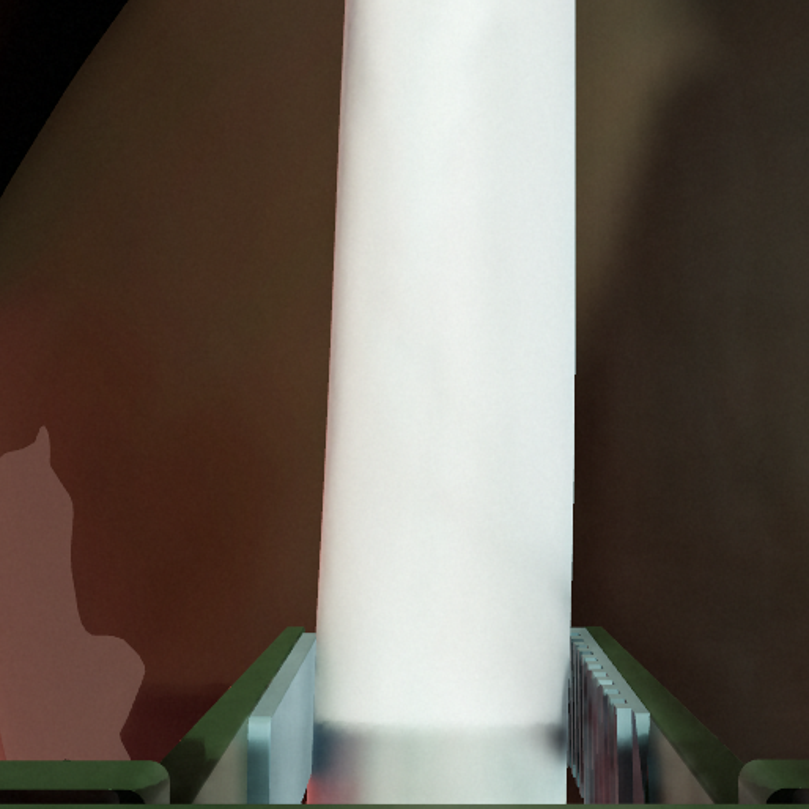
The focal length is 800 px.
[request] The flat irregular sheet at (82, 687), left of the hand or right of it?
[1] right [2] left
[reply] [2]
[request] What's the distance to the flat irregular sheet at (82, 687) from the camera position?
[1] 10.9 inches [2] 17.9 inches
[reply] [1]
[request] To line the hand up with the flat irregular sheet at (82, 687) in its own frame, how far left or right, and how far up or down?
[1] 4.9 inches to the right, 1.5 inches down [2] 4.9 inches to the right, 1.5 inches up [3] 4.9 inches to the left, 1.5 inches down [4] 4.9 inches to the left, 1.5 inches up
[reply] [3]
